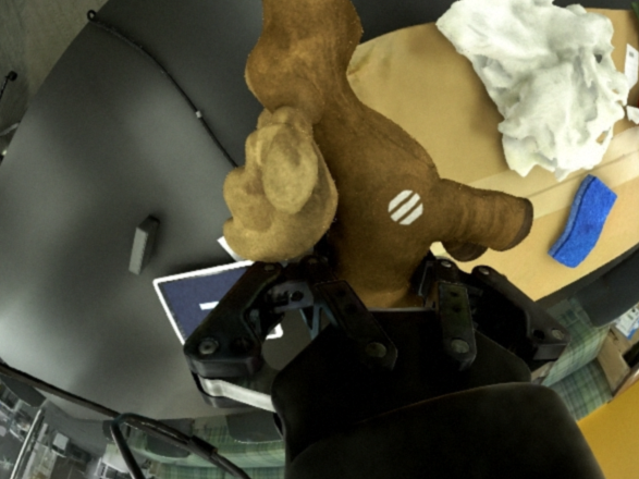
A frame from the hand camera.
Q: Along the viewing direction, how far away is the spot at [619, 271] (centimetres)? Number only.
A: 69.9
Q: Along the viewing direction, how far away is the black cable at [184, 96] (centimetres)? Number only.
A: 42.0
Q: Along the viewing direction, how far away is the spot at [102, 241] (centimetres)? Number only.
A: 57.9
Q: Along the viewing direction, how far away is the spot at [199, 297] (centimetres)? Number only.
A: 59.7
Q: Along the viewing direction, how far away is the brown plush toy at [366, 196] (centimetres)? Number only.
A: 11.5
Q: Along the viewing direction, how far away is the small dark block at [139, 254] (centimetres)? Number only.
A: 52.8
